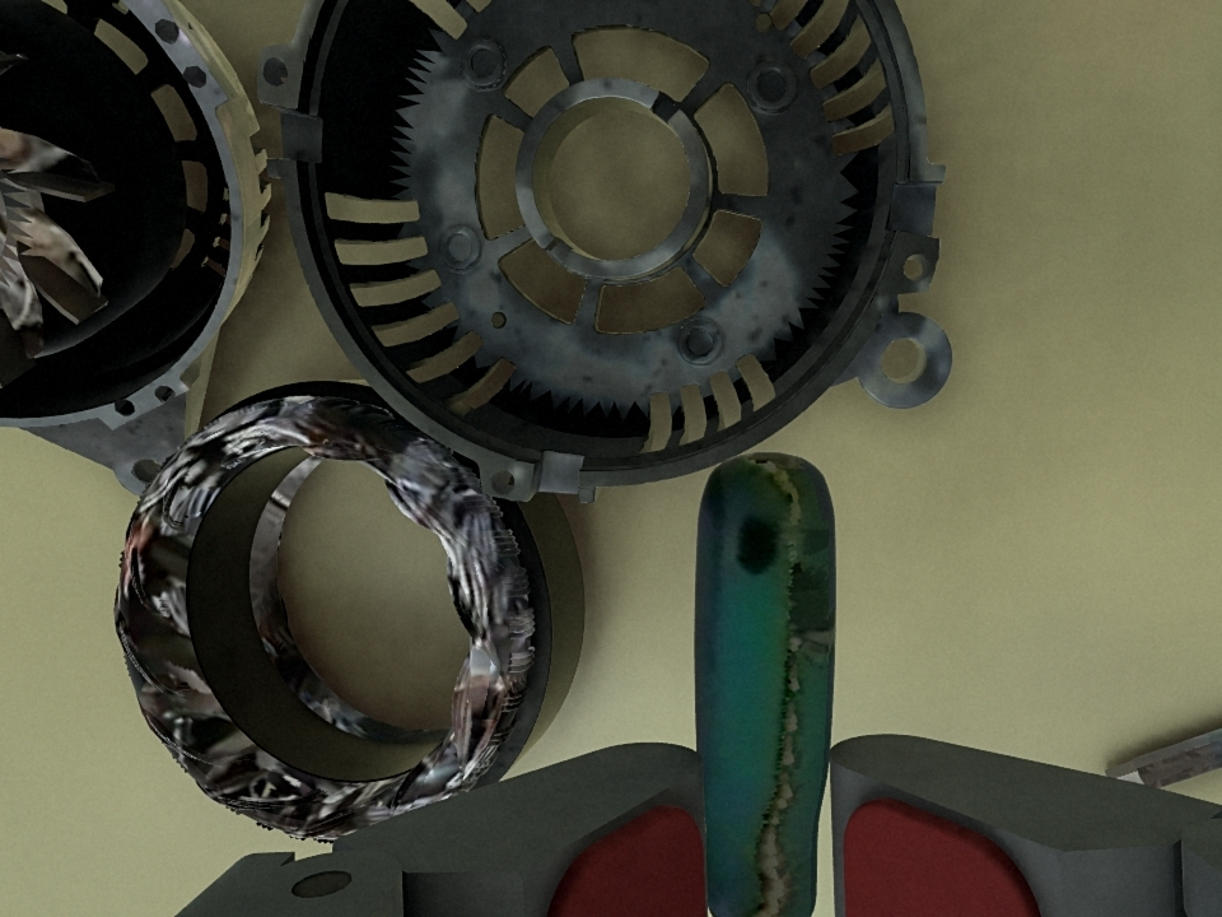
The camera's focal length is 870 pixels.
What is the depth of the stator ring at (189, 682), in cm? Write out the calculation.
Actual size: about 12.3 cm
Edges: (138, 500), (539, 739)
Apparent size = sqrt((539 - 138)^2 + (739 - 500)^2) = 467 px
Depth = focal length * actual size / apparent size = 870 * 12.3 / 467 = 22.9 cm
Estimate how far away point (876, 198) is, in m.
0.210
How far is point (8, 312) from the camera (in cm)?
21.5
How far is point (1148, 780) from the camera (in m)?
0.229
